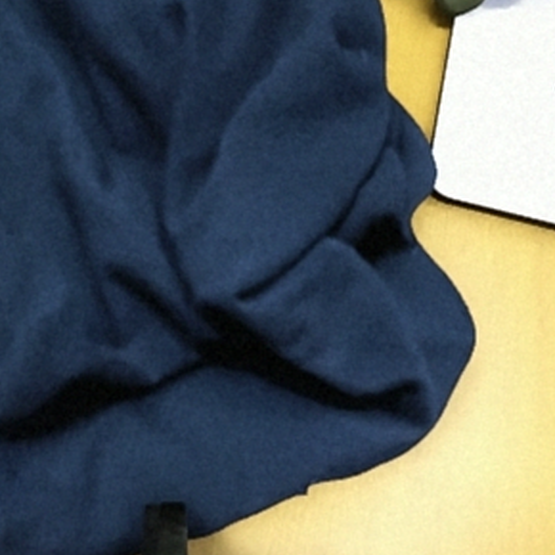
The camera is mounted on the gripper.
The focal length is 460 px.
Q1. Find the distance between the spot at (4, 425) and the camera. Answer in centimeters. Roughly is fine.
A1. ~10 centimeters.

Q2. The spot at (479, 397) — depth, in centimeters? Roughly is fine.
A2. ~16 centimeters.

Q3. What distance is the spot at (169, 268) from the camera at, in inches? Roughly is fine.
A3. ~5 inches.

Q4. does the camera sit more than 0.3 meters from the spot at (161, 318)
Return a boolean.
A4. False

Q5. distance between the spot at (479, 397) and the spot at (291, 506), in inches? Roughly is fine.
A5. ~3 inches.

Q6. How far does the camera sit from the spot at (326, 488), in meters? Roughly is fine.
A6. ~0.14 meters.

